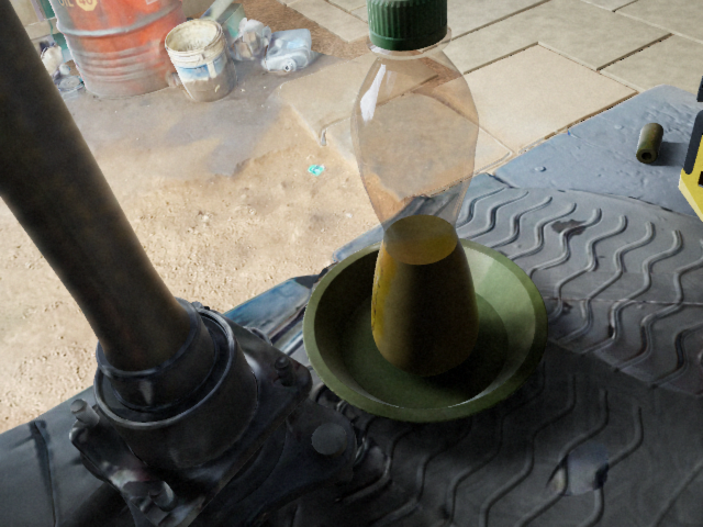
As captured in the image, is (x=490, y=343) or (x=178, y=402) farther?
(x=490, y=343)

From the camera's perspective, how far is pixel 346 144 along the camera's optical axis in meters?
2.25

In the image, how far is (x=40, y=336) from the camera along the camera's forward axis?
6.162ft

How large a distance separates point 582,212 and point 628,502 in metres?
0.21

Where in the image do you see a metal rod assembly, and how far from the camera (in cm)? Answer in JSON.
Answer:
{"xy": [201, 452], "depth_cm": 24.7}

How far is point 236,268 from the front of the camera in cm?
200.5

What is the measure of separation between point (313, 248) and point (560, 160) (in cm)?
155.5

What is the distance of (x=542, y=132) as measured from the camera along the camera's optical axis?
2164 millimetres

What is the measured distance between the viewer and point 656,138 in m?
0.46

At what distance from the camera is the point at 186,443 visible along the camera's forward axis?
240 mm

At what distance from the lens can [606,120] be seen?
508mm

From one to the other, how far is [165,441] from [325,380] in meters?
0.10

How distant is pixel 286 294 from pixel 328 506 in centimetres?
15.3

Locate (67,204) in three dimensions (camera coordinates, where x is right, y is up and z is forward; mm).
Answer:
(-81, 17, 176)

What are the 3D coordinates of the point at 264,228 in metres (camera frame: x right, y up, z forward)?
(-0.300, 0.119, 2.127)

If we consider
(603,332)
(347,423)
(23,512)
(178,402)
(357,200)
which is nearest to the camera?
(178,402)

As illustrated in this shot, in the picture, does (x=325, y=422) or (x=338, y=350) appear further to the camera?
(x=338, y=350)

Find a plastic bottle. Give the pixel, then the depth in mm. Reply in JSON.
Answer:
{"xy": [417, 134], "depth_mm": 230}

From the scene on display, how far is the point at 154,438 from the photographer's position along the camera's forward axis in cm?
23.4

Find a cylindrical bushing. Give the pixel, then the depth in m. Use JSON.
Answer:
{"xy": [649, 130], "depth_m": 0.464}
